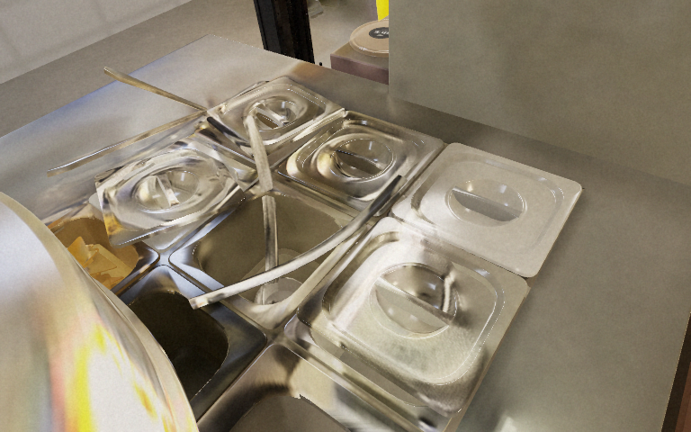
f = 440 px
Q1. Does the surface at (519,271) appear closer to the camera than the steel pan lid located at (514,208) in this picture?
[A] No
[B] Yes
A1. [B] Yes

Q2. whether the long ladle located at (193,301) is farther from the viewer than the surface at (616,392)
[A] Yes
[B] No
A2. [A] Yes

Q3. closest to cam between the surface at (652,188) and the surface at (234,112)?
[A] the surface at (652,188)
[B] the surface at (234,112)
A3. [A] the surface at (652,188)

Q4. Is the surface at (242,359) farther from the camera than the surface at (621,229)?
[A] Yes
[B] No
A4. [B] No

